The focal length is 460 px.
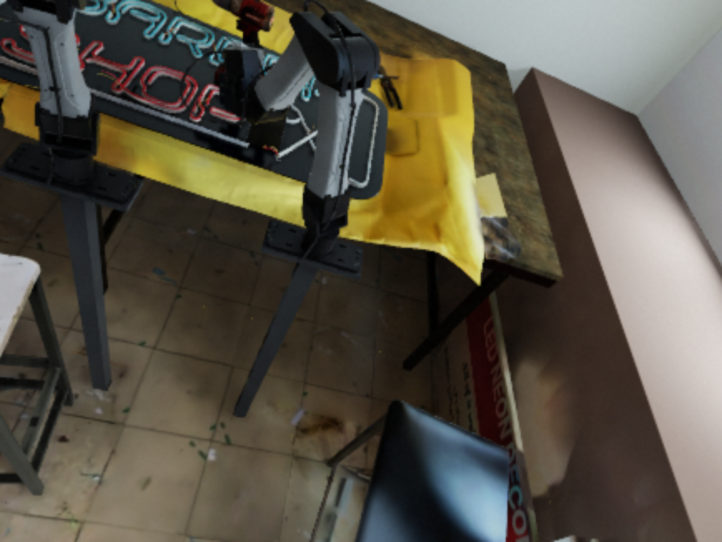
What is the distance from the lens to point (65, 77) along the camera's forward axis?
0.673 m

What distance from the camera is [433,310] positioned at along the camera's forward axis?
6.353 ft

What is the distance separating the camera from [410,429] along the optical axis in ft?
3.942

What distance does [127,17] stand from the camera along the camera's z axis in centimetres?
120.1

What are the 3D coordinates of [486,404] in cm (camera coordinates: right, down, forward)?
(42.1, 44.7, 151.5)

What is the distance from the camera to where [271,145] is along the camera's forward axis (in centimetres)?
109.7

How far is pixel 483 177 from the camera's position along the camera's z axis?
4.542 ft

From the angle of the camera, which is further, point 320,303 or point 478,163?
point 320,303

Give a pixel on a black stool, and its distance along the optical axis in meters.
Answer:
(426,492), 1.110 meters

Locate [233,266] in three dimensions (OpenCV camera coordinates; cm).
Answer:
(-55.9, -1.8, 203.1)

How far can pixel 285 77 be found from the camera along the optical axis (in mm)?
797

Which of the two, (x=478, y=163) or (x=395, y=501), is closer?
(x=395, y=501)

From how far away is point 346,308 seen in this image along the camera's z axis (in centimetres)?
212.0

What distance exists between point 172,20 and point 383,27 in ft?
2.703

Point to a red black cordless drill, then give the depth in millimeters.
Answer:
(258, 20), 1046 millimeters

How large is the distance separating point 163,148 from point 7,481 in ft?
3.220

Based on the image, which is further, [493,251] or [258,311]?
[258,311]

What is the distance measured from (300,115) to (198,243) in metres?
1.035

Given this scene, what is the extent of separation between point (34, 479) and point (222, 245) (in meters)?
1.109
